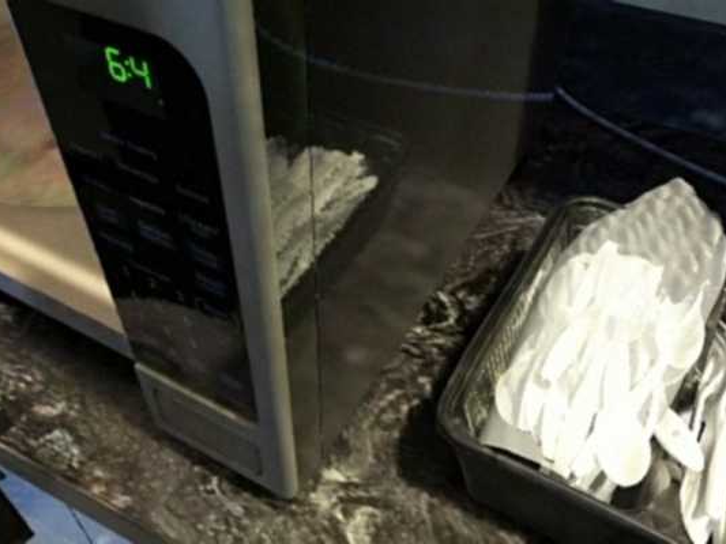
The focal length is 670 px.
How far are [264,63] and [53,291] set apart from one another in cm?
32.5

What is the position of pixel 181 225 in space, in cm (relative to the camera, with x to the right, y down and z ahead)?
(-7.0, -1.8, 25.8)

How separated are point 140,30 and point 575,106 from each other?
0.588 m

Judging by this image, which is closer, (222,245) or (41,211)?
(222,245)

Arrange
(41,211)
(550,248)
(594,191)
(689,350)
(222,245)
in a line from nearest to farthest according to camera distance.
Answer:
(222,245) < (689,350) < (550,248) < (41,211) < (594,191)

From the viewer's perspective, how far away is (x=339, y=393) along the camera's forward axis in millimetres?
384

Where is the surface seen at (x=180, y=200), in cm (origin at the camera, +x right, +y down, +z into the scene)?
(-6.7, -2.6, 24.8)

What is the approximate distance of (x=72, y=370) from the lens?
1.531ft

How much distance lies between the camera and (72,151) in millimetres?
263

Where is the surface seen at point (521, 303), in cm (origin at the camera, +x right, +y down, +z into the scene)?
(10.0, 2.0, 42.7)

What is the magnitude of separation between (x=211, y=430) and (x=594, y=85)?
0.549 meters

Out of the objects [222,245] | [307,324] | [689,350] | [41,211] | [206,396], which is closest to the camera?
[222,245]

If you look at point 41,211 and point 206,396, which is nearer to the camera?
point 206,396

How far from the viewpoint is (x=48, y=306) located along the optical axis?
46.4 centimetres

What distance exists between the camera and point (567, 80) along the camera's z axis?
71.9 centimetres

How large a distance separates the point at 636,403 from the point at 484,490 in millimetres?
98

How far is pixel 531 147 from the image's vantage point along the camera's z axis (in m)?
0.669

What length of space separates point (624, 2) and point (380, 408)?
48.2 centimetres

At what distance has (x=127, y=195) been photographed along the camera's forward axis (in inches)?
10.39

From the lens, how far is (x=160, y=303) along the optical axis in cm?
30.9

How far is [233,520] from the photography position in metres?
0.395

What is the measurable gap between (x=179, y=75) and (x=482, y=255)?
1.276ft

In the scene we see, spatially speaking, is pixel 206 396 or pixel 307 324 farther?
pixel 206 396
